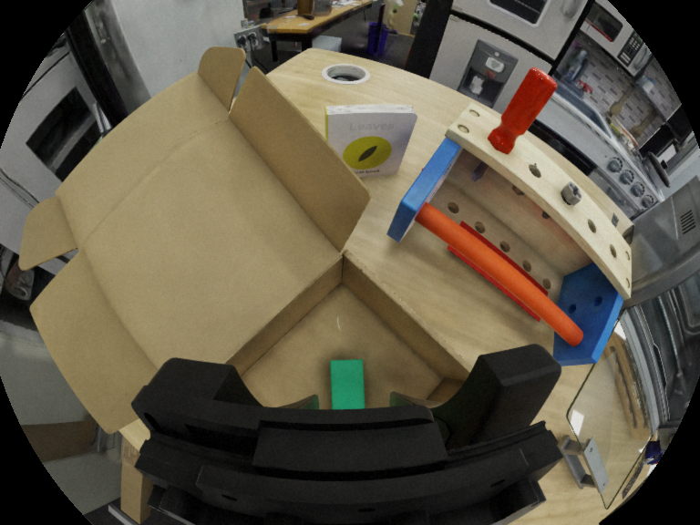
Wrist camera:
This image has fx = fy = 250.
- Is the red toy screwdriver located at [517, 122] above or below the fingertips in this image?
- In the image, the red toy screwdriver located at [517, 122] is above the fingertips.
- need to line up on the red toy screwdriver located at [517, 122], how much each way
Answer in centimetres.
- Approximately 12.4 cm to the right and 18.0 cm up.
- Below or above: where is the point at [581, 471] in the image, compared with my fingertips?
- The point at [581, 471] appears below the fingertips in the image.
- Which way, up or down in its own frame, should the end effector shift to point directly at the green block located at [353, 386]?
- In the tool frame, pointing straight at the green block located at [353, 386] requires the gripper to move down.
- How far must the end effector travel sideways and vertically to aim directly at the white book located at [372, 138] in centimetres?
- That's 2.3 cm to the right and 16.8 cm up.
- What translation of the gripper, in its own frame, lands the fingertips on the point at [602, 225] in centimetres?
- The fingertips need to go 24.9 cm to the right, 11.0 cm up and 5.3 cm forward.
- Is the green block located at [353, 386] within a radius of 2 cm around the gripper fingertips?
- Nope
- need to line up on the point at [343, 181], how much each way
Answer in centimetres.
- 0.6 cm to the left and 12.6 cm up, then it's aligned.
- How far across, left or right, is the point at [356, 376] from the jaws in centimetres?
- Around 0.4 cm to the right.
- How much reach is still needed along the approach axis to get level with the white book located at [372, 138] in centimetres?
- Estimated 15.5 cm.
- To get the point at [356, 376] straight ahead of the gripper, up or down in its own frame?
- To aim directly at the point at [356, 376], the end effector must shift, in its own frame, down.
